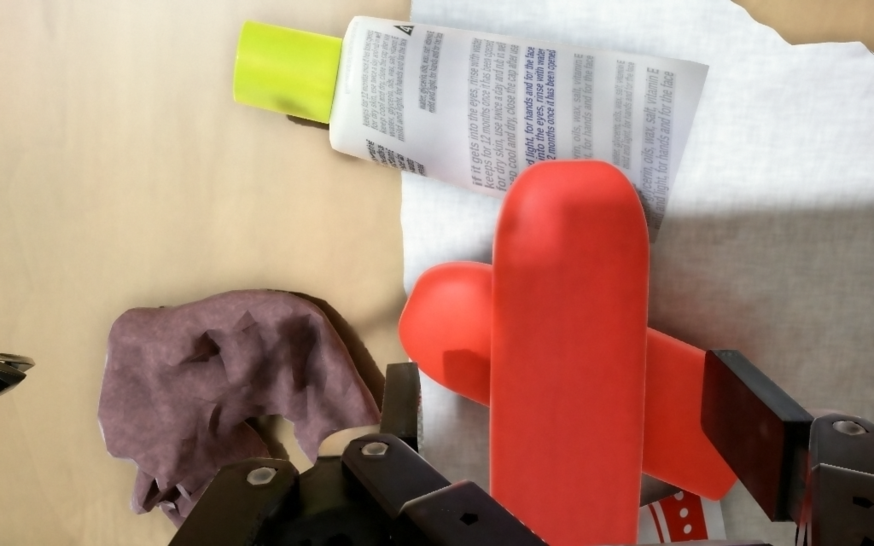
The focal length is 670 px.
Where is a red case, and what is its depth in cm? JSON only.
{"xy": [580, 396], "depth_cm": 17.1}
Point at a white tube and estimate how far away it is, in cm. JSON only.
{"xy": [473, 84], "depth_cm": 16.7}
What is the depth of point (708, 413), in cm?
15.8
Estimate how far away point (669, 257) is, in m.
0.203
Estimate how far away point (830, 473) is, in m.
0.095
